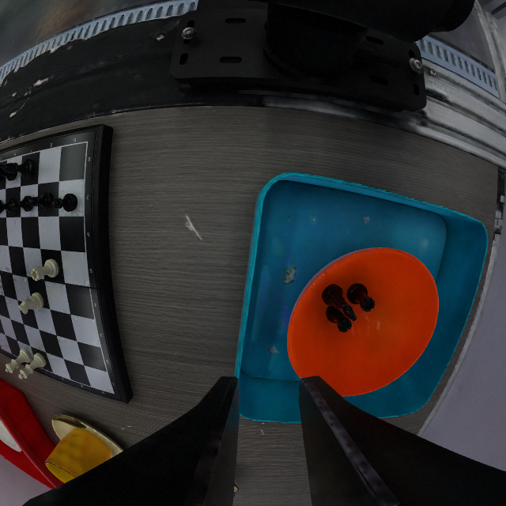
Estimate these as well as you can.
(1) How far should you strafe to line up with the black chess pawn at pixel (45, 198) (inches)?
Solution: Around 7.5 inches left.
(2) Distance between end-effector fingertips and pixel (136, 220) (inches)?
Solution: Looks like 7.1 inches.
(3) How much space is there between your fingertips and pixel (439, 160) (inches)?
Solution: The fingertips are 9.6 inches from pixel (439, 160).
(4) Tell me the up/down offset of pixel (187, 226) relative to the end effector's line of sight in the wrist image. (in inches)
Solution: Looks like 3.7 inches up.
(5) Side of pixel (187, 226) with respect to the end effector: left or right?
Solution: Left, that's it.
(6) Up or down relative to the camera picture to get the arm pointing at the black chess pawn at pixel (45, 198)?
Solution: Go up to aim at the black chess pawn at pixel (45, 198).
